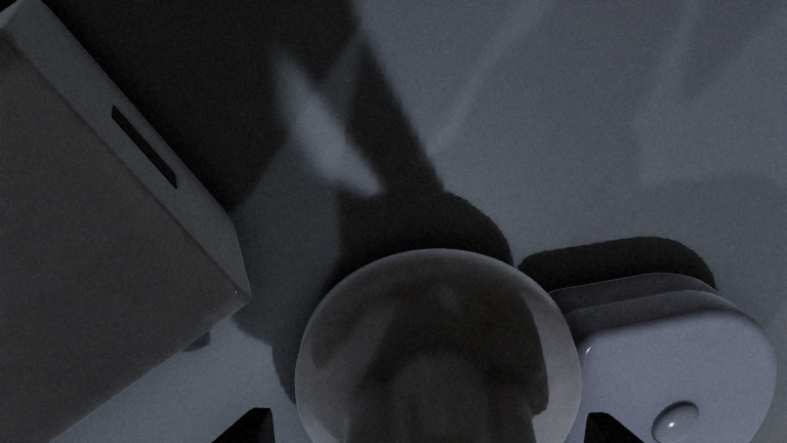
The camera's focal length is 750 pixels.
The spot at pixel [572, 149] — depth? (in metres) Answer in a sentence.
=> The range from the camera to the spot at pixel [572, 149] is 0.135 m.
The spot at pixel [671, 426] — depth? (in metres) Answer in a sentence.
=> The range from the camera to the spot at pixel [671, 426] is 0.146 m.
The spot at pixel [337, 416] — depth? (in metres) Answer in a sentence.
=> The range from the camera to the spot at pixel [337, 416] is 0.124 m.
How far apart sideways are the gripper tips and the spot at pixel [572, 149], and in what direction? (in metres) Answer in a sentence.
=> The arm's lateral step to align the jaws with the spot at pixel [572, 149] is 0.026 m right.
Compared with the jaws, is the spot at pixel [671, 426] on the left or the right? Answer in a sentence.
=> To center on the spot at pixel [671, 426], the arm must translate right.
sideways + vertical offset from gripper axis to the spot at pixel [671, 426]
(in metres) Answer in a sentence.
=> In the gripper's own frame, pointing the fingers straight at the spot at pixel [671, 426] calls for a shift of 0.048 m right and 0.019 m down.
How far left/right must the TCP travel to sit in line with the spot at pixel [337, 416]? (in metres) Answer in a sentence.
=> The TCP must translate sideways to align with the spot at pixel [337, 416], by 0.015 m left.
